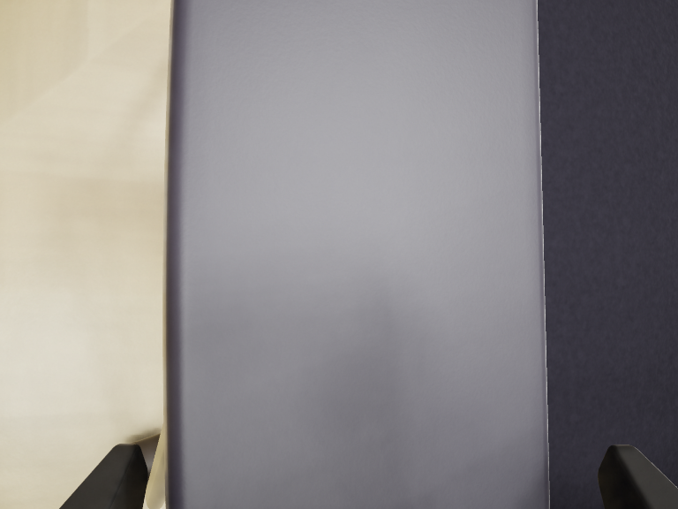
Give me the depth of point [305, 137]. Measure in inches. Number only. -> 3.8
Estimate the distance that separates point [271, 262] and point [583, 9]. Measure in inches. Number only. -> 14.0
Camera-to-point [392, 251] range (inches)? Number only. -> 4.0
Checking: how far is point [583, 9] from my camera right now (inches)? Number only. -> 14.4
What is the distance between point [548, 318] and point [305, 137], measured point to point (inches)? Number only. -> 11.5
